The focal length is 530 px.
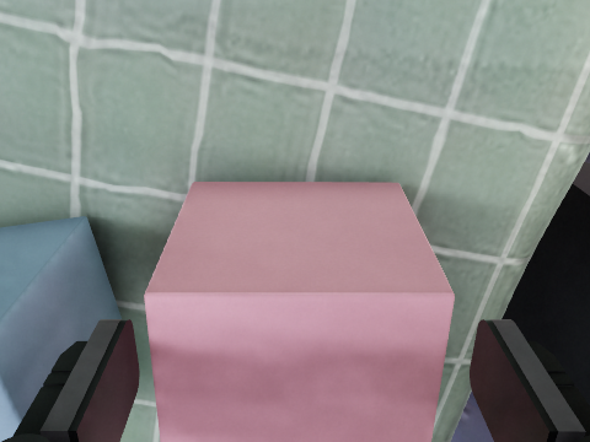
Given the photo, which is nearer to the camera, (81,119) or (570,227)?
(81,119)

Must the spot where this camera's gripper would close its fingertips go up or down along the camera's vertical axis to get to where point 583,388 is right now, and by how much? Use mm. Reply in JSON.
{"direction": "down", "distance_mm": 80}

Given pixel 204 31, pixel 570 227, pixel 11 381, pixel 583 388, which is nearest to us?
pixel 11 381

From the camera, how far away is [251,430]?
133mm

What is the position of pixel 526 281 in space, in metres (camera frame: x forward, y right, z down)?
(0.443, 0.191, 0.050)

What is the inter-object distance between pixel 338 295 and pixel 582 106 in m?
0.112

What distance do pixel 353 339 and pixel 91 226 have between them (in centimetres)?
11.0

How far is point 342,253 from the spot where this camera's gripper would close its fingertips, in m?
0.024

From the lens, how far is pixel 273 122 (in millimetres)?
171

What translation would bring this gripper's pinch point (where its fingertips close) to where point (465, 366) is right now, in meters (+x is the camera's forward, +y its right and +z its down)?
(0.078, 0.067, 0.030)

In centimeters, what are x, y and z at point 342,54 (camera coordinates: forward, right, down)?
(16.2, 1.4, -5.1)

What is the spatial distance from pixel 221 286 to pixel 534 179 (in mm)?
119

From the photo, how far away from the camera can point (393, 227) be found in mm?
148

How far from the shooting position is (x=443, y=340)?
0.401 ft

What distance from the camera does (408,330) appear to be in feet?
0.397

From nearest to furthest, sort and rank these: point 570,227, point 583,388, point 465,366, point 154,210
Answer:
1. point 154,210
2. point 465,366
3. point 583,388
4. point 570,227

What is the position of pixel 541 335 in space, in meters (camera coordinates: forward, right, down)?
(0.406, 0.186, 0.087)

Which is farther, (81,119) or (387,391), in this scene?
(81,119)

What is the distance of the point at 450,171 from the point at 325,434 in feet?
0.309

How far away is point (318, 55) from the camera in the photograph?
16.2 cm

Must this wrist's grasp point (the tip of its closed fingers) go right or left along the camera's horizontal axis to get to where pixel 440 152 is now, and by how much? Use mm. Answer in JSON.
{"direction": "right", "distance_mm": 45}

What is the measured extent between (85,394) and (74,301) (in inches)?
2.69

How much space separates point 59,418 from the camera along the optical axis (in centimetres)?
9.8

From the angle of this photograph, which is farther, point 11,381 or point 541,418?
point 11,381

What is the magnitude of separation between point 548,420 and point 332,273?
5.2cm

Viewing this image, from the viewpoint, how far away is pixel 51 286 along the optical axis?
153 millimetres

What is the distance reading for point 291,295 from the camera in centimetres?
11.7
